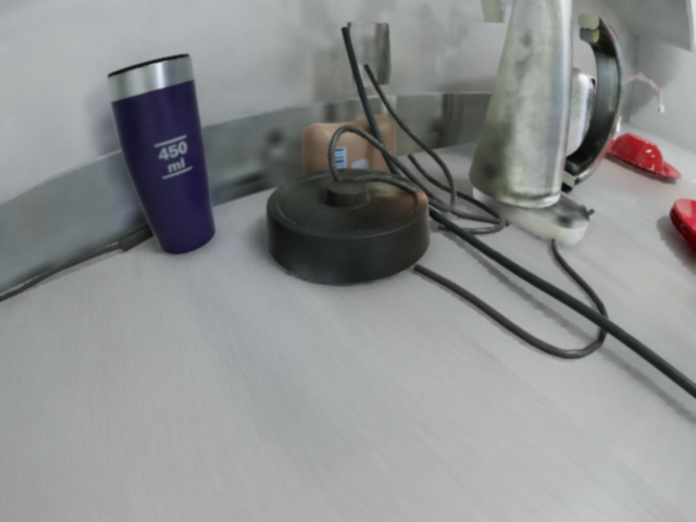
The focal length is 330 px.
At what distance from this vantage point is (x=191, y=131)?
244mm

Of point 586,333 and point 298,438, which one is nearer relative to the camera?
point 298,438

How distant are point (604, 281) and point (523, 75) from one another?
21.0 cm

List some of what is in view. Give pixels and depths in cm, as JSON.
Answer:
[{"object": "purple thermos", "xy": [162, 164], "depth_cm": 23.5}, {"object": "black disc", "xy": [317, 234], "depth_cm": 23.9}, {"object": "plate", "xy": [671, 170], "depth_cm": 53.4}, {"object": "metal jug", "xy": [534, 141], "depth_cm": 28.0}]

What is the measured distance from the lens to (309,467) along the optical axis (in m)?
0.142

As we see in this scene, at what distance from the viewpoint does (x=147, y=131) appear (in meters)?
0.215

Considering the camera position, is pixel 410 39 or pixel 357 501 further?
pixel 410 39

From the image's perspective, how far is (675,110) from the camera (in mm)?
1007

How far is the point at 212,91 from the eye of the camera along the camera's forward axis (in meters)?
0.323

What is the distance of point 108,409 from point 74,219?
0.237 m

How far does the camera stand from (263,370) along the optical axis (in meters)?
0.191

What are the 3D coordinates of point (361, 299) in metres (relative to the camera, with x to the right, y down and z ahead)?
(0.010, 0.028, 0.241)

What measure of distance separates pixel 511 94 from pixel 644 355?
10.26 inches

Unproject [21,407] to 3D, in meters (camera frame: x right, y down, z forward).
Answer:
(-0.240, 0.107, 0.142)

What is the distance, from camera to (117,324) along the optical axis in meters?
0.218

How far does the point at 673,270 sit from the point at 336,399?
15.46 inches

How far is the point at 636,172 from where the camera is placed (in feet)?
1.730

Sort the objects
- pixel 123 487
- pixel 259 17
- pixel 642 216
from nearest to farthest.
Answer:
pixel 123 487, pixel 259 17, pixel 642 216
